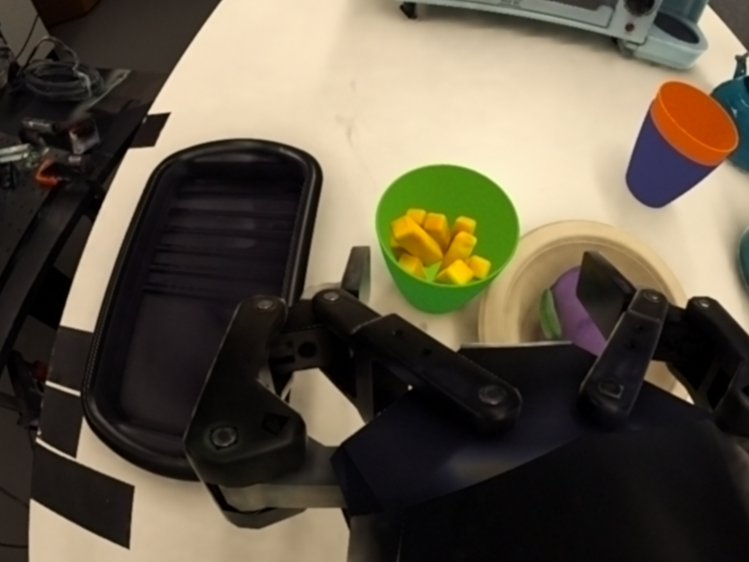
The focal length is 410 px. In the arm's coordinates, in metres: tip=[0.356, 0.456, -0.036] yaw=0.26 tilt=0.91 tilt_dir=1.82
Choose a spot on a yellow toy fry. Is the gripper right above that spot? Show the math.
Yellow toy fry: pixel (412, 231)
Going straight down, the gripper lands at: (463, 284)
Error right in the image ≈ -0.025 m
Error up in the image ≈ 0.026 m
Image right, in the arm's axes = (cos(yaw), sin(yaw)) = (cos(0.26), sin(0.26)) = (0.966, 0.257)
Image up, in the arm's axes = (-sin(yaw), cos(yaw)) = (-0.257, 0.966)
Move = error right × image right + error up × image up = -0.025 × (0.966, 0.257) + 0.026 × (-0.257, 0.966) = (-0.031, 0.019) m
New position = tip + move = (0.356, 0.456) + (-0.031, 0.019) = (0.325, 0.475) m
Length of the move = √((-0.031)² + 0.019²) = 0.036 m
Lined up (within 0.02 m)? 0.036 ≥ 0.02, so no
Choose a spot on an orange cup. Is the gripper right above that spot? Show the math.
Orange cup: pixel (691, 113)
Going straight down, the gripper lands at: (463, 284)
Error right in the image ≈ 0.220 m
Error up in the image ≈ 0.161 m
Image right, in the arm's axes = (cos(yaw), sin(yaw)) = (cos(0.26), sin(0.26)) = (0.966, 0.257)
Image up, in the arm's axes = (-sin(yaw), cos(yaw)) = (-0.257, 0.966)
Move = error right × image right + error up × image up = 0.220 × (0.966, 0.257) + 0.161 × (-0.257, 0.966) = (0.171, 0.212) m
New position = tip + move = (0.356, 0.456) + (0.171, 0.212) = (0.527, 0.668) m
Length of the move = √(0.171² + 0.212²) = 0.272 m
Lined up (within 0.02 m)? 0.272 ≥ 0.02, so no
